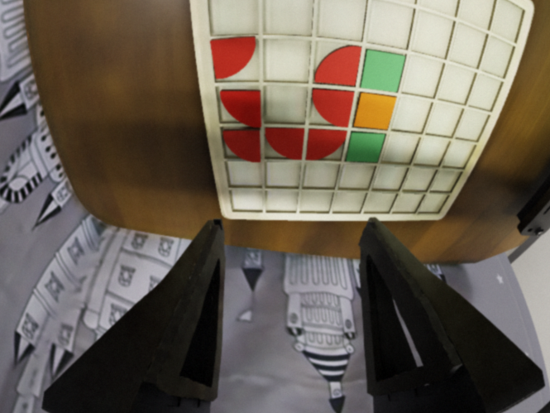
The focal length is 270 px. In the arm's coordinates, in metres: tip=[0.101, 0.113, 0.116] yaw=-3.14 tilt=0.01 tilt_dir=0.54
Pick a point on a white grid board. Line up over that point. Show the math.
White grid board: at (436, 155)
Going straight down, the gripper lands at: (286, 113)
Gap right in the image: about 0.121 m
Gap up in the image: about -0.028 m
Image right, in the arm's axes = (cos(yaw), sin(yaw)) = (cos(-3.14), sin(-3.14)) = (-1.000, -0.002)
Image up, in the arm's axes = (-sin(yaw), cos(yaw)) = (0.002, -1.000)
Move = gap right * image right + gap up * image up = 0.121 * (-1.000, -0.002) + (-0.028) * (0.002, -1.000) = (-0.121, 0.028) m
Goal = tip + move = (0.101, 0.113) + (-0.121, 0.028) = (-0.020, 0.141) m
Distance to move = sqrt((-0.121)^2 + 0.028^2) = 0.124 m
Lined up already (within 0.02 m)? 0.124 >= 0.02, so no
